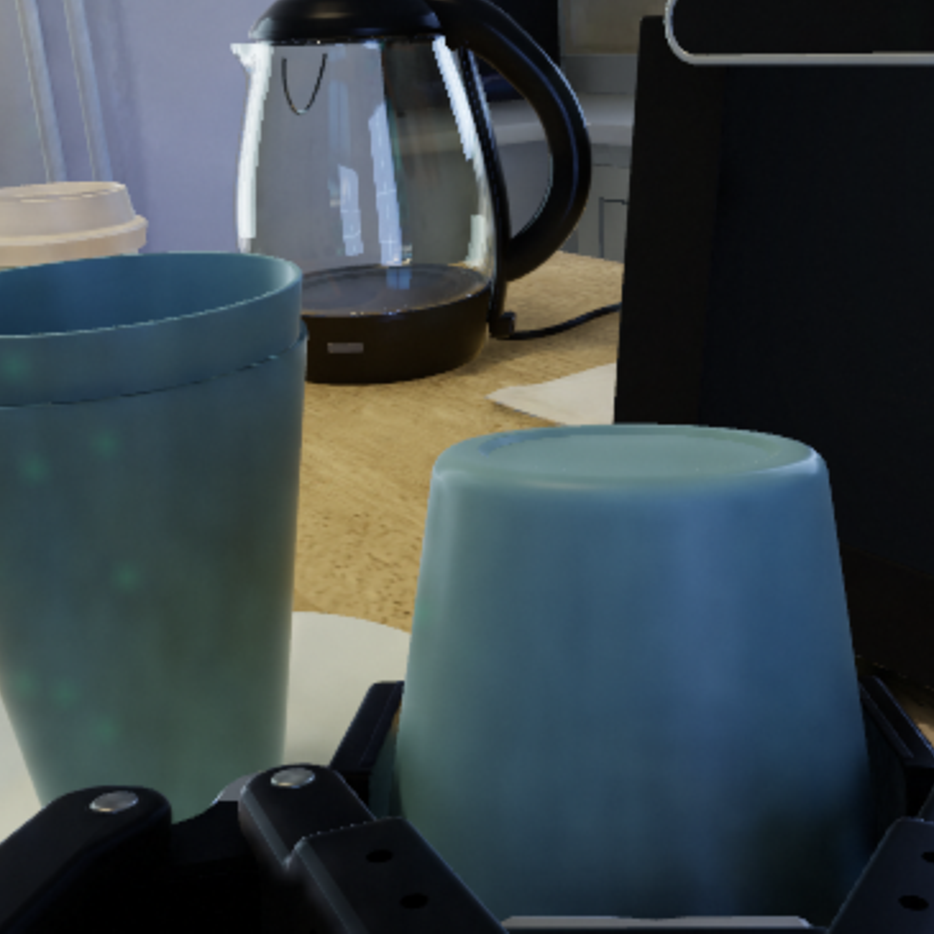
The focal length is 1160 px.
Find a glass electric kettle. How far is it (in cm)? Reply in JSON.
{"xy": [354, 83], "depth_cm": 62.9}
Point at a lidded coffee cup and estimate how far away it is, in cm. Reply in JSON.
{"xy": [47, 226], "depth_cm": 58.5}
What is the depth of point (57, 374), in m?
0.22
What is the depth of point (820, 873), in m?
0.14
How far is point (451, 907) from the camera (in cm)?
9.8
